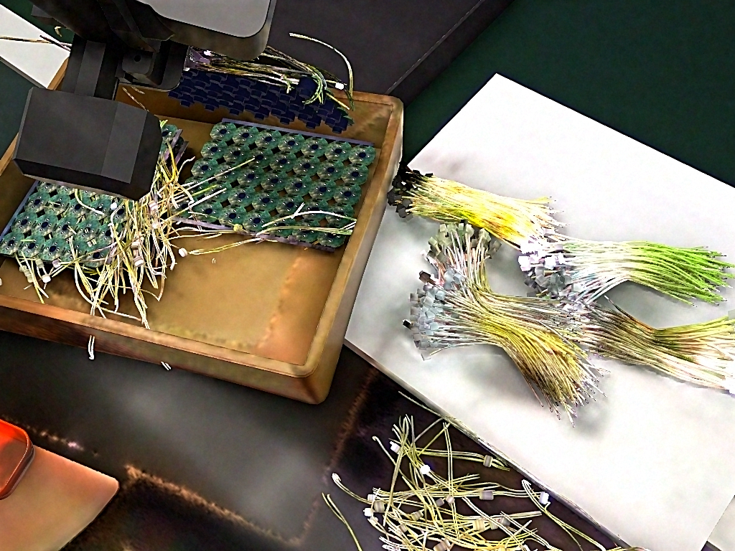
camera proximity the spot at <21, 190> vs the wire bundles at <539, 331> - the wire bundles at <539, 331>
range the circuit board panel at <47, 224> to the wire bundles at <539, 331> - 13.7in
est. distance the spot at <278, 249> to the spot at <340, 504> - 7.1in
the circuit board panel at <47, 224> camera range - 21.1in
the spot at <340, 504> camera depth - 17.1in
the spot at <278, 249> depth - 20.7in
